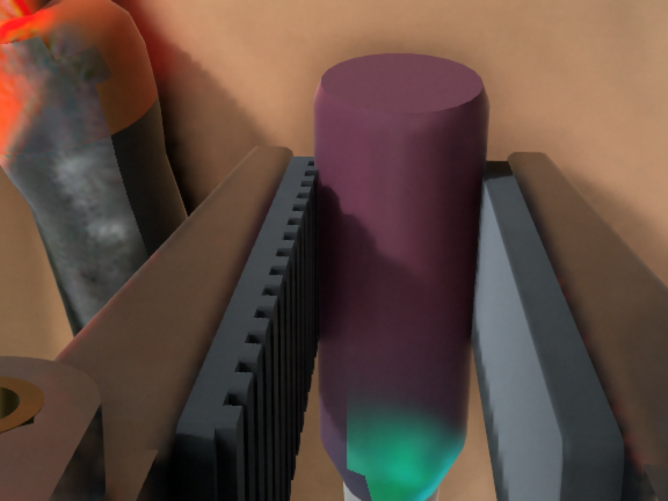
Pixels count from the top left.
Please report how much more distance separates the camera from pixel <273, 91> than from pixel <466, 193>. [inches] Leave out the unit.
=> 1.0
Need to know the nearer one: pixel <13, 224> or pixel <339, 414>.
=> pixel <339, 414>
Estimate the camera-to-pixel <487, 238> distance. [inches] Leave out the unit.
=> 3.9
